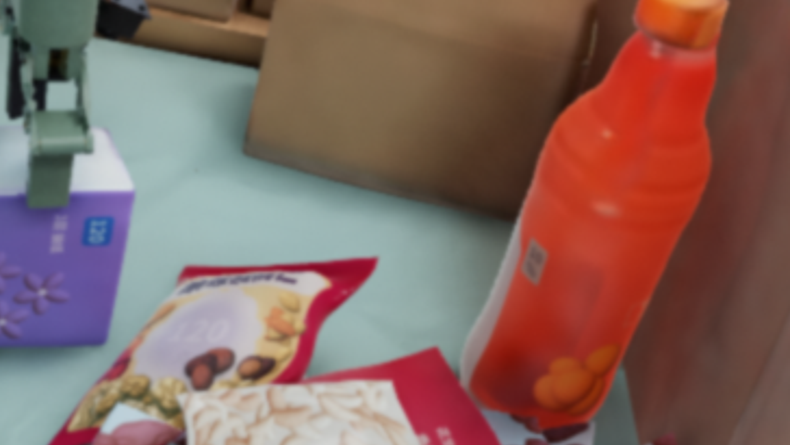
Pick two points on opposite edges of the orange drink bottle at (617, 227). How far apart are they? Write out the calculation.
Real size ≈ 8.4 cm
Endpoints: (527, 191), (672, 249)
Size in the image = √((672 - 527)² + (249 - 191)²) = 156 px
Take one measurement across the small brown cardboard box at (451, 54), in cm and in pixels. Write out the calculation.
Real size ≈ 21.9 cm
Endpoints: (271, 12), (583, 85)
Size in the image = √((583 - 271)² + (85 - 12)²) = 320 px
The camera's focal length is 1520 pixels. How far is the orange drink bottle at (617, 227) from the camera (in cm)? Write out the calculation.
Distance = focal length × real size / size in the image = 1520 × 8.4 / 156 = 81.8 cm
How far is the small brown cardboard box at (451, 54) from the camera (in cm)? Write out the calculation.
Distance = focal length × real size / size in the image = 1520 × 21.9 / 320 = 104.0 cm
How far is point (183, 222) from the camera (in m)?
1.048
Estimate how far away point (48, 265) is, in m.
0.885
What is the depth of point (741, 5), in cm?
86.6
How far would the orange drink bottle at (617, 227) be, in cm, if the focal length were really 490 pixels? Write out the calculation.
Distance = focal length × real size / size in the image = 490 × 8.4 / 156 = 26.4 cm
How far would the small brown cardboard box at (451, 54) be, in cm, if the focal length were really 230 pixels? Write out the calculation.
Distance = focal length × real size / size in the image = 230 × 21.9 / 320 = 15.7 cm
